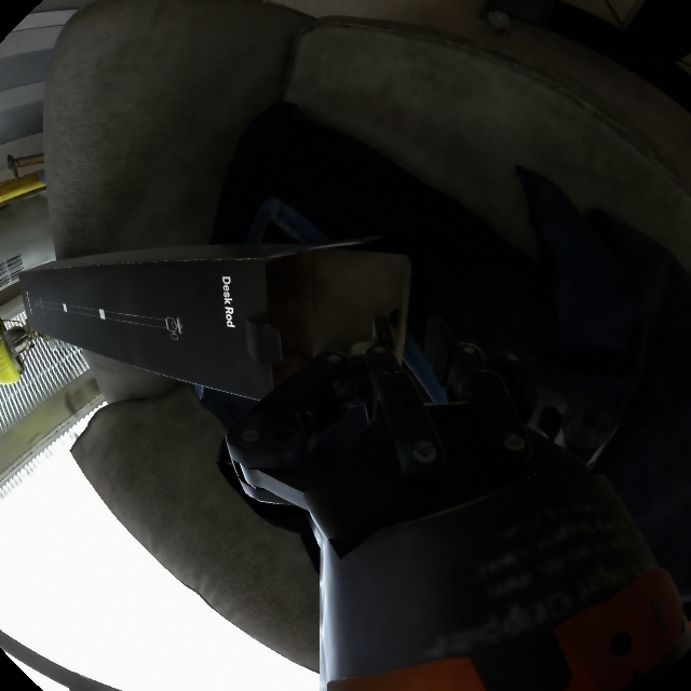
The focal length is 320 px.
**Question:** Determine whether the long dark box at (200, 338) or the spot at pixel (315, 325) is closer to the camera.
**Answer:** the long dark box at (200, 338)

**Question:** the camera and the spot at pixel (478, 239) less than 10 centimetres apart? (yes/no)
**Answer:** no

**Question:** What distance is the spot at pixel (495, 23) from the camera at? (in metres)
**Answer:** 0.332 metres

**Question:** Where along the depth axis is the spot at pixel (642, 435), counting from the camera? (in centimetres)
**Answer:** 16.5 centimetres

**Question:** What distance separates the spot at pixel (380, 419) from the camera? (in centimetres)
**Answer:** 9.5 centimetres

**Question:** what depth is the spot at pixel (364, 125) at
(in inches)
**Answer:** 10.5 inches

